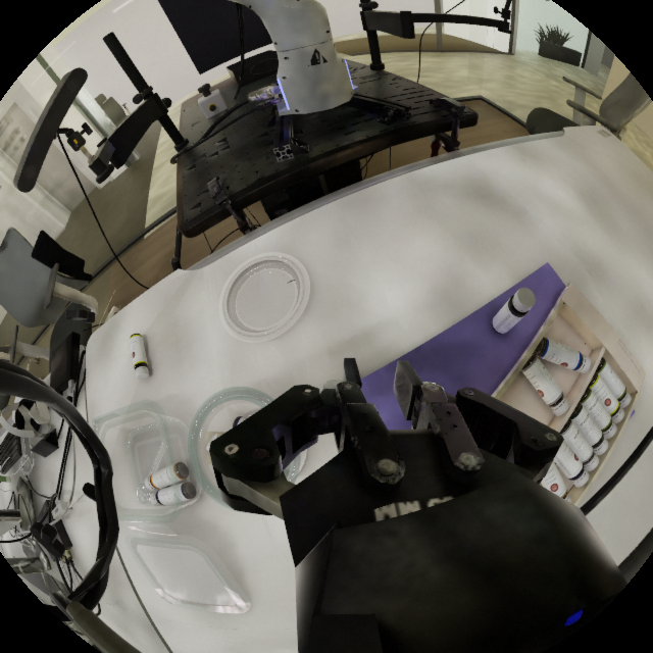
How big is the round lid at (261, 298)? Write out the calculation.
True span: about 13.4 cm
Opposite edges: (228, 332), (299, 261)
Apparent span = sqrt((299 - 228)^2 + (332 - 261)^2) = 100 px
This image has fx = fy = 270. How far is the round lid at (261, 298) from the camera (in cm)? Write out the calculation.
Depth = focal length * true span / apparent span = 270 * 13.4 / 100 = 36.2 cm
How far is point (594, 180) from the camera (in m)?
0.32
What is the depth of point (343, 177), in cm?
53.2
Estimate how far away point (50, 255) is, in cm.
77.5
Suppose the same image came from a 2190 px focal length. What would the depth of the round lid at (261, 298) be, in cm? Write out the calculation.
Depth = focal length * true span / apparent span = 2190 * 13.4 / 100 = 293.5 cm
